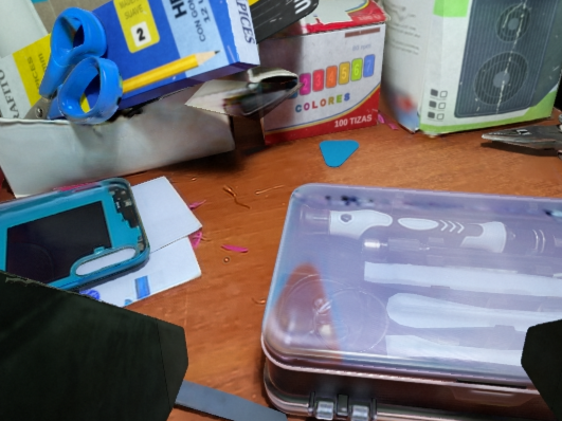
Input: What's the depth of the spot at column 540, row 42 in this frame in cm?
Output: around 25.1cm
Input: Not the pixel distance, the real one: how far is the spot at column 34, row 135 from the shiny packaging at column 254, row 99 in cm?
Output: around 12.1cm
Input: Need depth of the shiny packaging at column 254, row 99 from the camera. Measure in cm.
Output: around 23.4cm
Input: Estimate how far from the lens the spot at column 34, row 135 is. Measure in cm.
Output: around 23.0cm
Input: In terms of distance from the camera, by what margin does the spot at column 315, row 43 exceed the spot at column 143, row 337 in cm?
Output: around 17.2cm
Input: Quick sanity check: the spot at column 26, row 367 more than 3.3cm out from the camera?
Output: yep
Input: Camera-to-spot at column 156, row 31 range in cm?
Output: around 19.1cm
